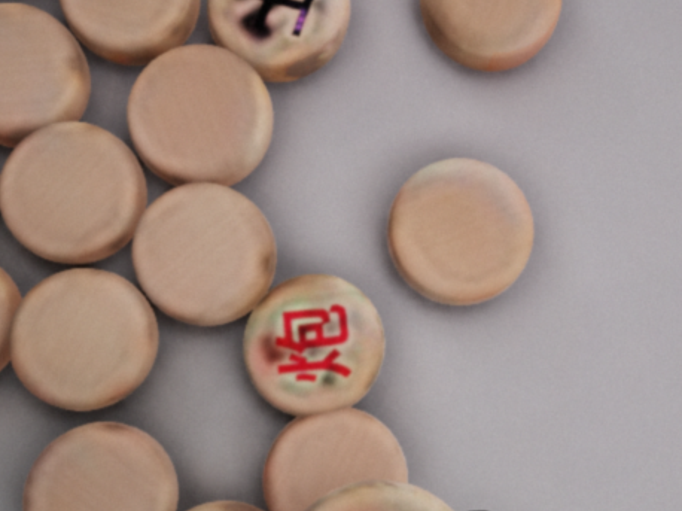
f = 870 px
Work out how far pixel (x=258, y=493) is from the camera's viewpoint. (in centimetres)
16.3 centimetres or so.
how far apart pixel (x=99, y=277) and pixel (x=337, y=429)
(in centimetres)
About 5.1 centimetres, straight-line.
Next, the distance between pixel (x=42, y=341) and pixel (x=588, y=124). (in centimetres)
They're about 11.3 centimetres apart.
